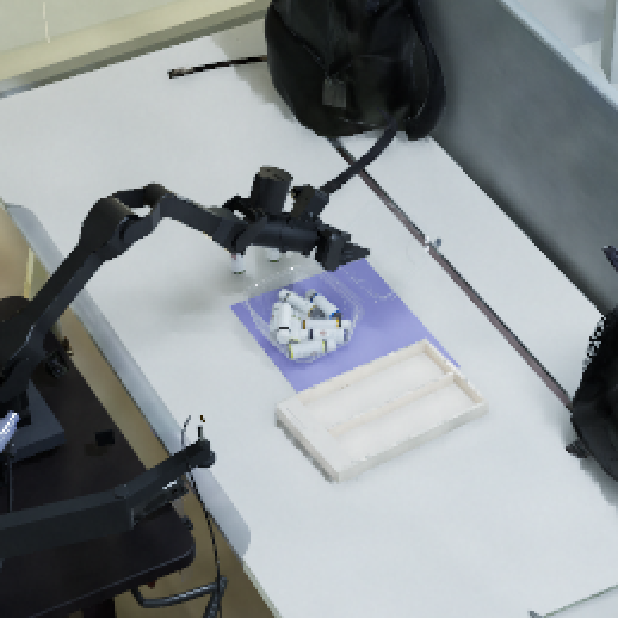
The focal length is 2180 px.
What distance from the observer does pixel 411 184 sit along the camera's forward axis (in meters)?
3.904

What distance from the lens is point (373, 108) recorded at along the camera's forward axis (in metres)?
3.950

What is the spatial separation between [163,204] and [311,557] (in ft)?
1.929

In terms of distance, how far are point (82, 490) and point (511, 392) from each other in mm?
705

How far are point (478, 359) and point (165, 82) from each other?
0.983 meters

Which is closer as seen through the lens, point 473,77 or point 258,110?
point 473,77

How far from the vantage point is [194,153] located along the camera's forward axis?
399.6cm

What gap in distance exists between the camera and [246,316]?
11.944 feet

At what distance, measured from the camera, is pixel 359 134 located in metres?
4.025

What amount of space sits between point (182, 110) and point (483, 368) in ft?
2.971

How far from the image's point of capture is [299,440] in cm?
340.3

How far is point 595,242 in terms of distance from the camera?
3.596 metres

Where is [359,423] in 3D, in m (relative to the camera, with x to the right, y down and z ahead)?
(0.079, 0.180, 3.421)

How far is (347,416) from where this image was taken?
3444mm

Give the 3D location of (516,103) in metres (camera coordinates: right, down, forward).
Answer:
(0.351, -0.347, 3.693)
